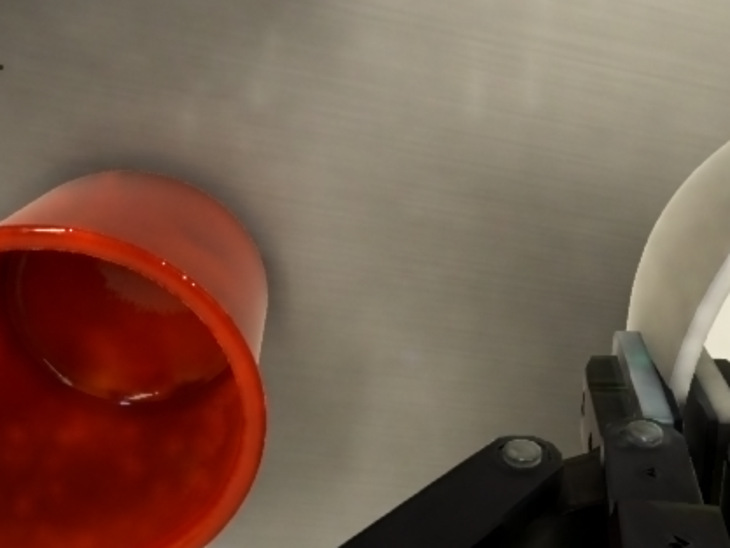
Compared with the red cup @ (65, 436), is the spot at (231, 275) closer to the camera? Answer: Yes.
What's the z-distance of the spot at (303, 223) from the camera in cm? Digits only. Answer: 26.4
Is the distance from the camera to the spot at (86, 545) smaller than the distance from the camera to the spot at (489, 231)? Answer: Yes.
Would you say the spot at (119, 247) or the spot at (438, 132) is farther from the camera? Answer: spot at (438, 132)
